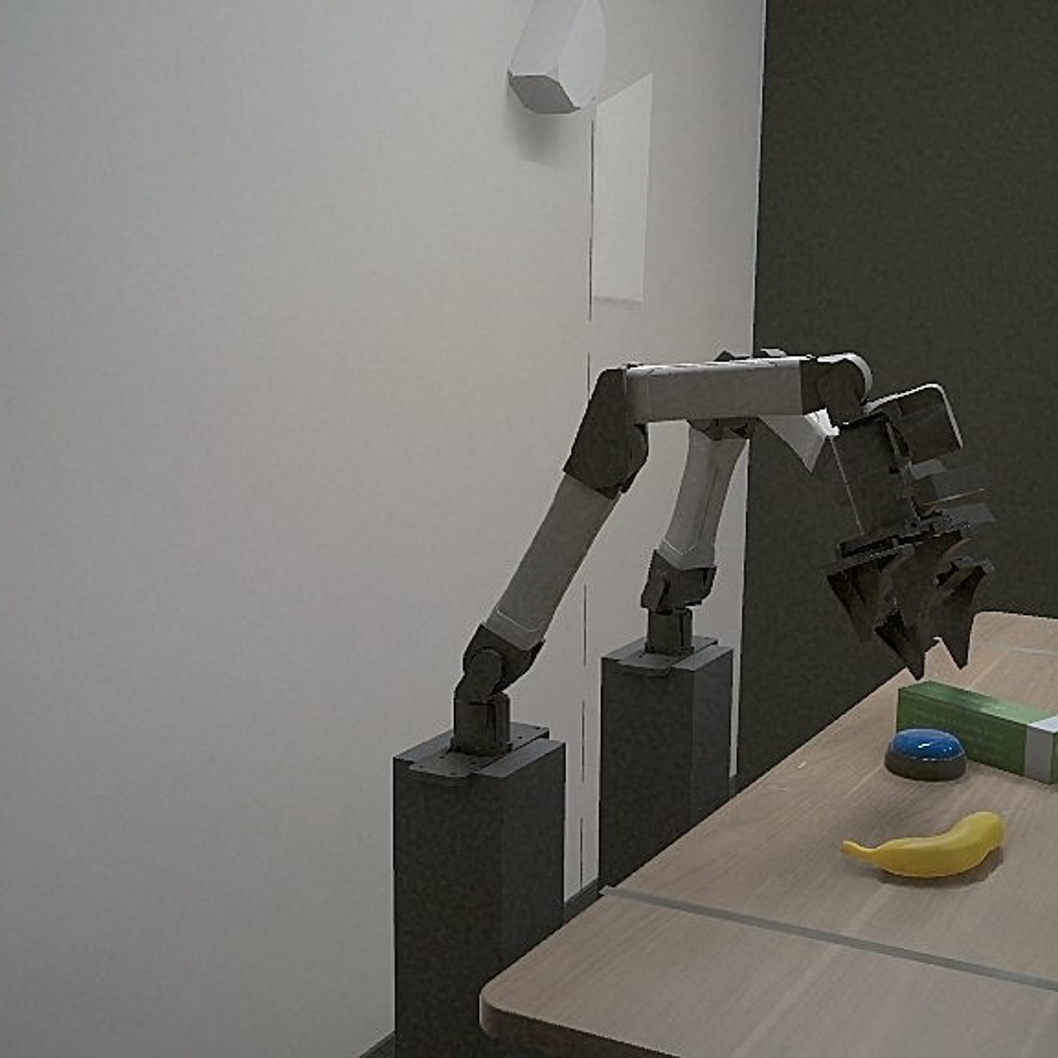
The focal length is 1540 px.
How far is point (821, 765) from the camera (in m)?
1.68
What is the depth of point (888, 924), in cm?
127.7
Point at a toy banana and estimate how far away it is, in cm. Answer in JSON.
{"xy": [959, 840], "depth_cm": 137.4}
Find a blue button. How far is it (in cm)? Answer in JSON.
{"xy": [930, 750], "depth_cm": 163.1}
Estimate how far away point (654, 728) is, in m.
2.11
